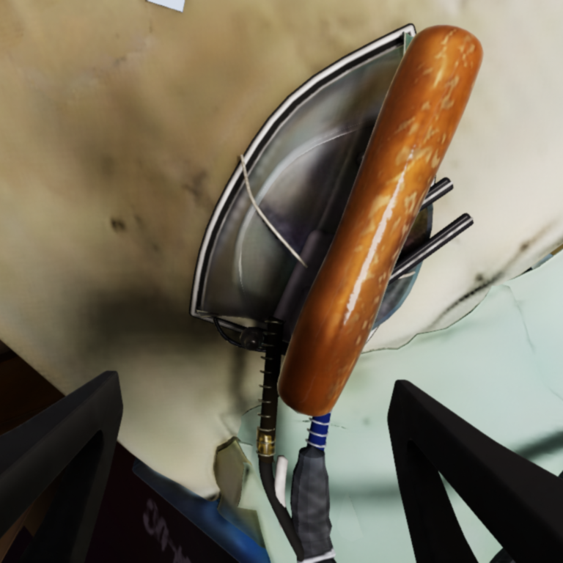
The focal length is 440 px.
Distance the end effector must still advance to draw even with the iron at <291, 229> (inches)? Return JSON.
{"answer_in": 5.1}
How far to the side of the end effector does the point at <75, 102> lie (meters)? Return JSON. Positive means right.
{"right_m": -0.107}
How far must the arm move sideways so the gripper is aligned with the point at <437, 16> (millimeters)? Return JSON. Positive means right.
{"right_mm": 99}
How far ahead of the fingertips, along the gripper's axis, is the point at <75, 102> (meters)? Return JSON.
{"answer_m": 0.185}
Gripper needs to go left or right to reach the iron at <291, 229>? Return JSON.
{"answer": "right"}
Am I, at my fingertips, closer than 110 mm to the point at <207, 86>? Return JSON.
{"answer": false}
